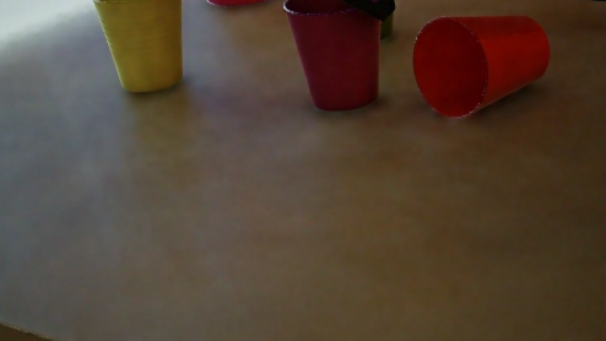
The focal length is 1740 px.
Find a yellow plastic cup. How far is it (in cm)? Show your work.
Location: (126, 26)
Edges: (104, 33), (181, 32)
Size in the image = √((181 − 104)² + (33 − 32)²) = 77 px
Real size ≈ 6.4 cm
Distance from the camera = focal length × real size / size in the image = 1740 × 6.4 / 77 = 144.6 cm
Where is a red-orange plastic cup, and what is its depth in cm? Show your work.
Location: (458, 53)
Edges: (413, 69), (548, 64)
Size in the image = √((548 − 413)² + (69 − 64)²) = 135 px
Real size ≈ 10.1 cm
Distance from the camera = focal length × real size / size in the image = 1740 × 10.1 / 135 = 130.2 cm
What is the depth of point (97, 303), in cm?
109.0
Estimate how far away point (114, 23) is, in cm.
142.3
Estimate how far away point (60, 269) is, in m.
1.15
